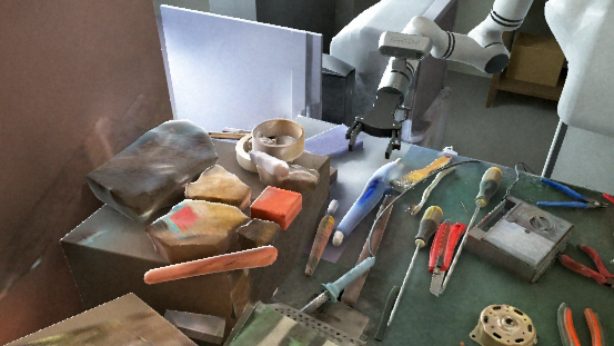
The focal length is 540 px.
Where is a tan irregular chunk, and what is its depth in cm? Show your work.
Position in the image: (218, 188)
Edge pixels: (196, 180), (250, 193)
Size in pixels = sqrt((250 - 196)^2 + (193 - 180)^2) = 56 px
Actual size: about 8.7 cm
Depth = focal length * actual size / size in pixels = 540 * 8.7 / 56 = 83.9 cm
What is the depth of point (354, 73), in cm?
194.1
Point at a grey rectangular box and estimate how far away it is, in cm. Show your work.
Position in the image: (537, 233)
Edge pixels: (485, 218), (554, 255)
Size in pixels = sqrt((554 - 485)^2 + (255 - 218)^2) = 78 px
Actual size: about 13.2 cm
Depth = focal length * actual size / size in pixels = 540 * 13.2 / 78 = 91.4 cm
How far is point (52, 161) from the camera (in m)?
0.767
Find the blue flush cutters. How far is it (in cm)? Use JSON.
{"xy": [596, 205], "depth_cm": 106.1}
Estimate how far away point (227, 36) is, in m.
1.805
